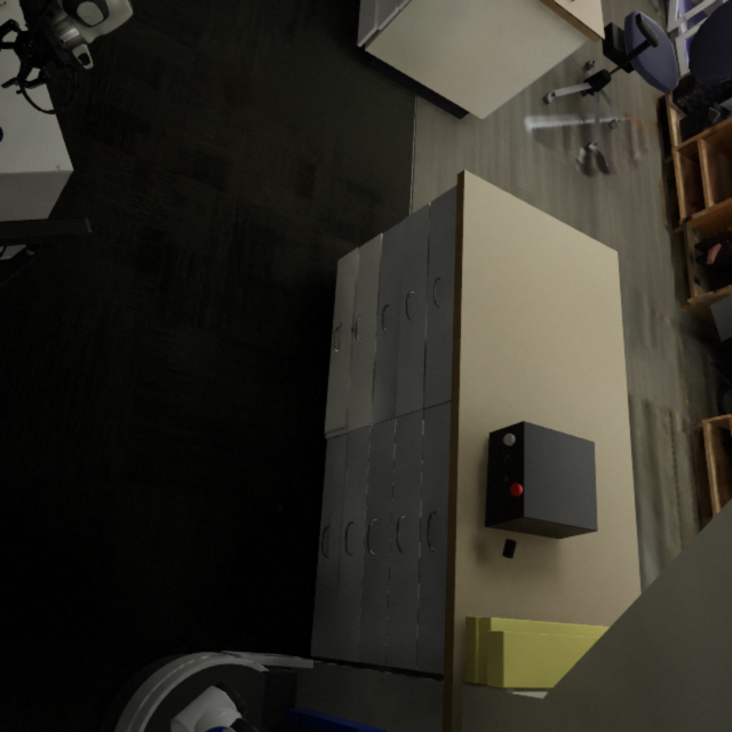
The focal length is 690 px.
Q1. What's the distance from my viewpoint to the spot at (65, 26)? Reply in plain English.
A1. The spot at (65, 26) has a depth from the camera of 5.0 feet.

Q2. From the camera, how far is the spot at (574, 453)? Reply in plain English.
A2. Along the camera's viewing axis, the spot at (574, 453) is 6.8 feet out.

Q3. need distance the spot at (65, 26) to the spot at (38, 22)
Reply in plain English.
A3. The Euclidean distance from the spot at (65, 26) to the spot at (38, 22) measures 0.4 feet.

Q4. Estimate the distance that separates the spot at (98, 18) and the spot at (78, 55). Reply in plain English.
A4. A straight line from the spot at (98, 18) to the spot at (78, 55) would be 0.4 feet long.

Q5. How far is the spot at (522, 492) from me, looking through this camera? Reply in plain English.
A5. The distance from the camera to the spot at (522, 492) is 6.2 feet.

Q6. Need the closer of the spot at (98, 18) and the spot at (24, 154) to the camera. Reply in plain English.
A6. In the comparison between the spot at (98, 18) and the spot at (24, 154), the closer to the camera is the spot at (98, 18).

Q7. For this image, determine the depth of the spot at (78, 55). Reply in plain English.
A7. The range from the camera to the spot at (78, 55) is 5.2 feet.

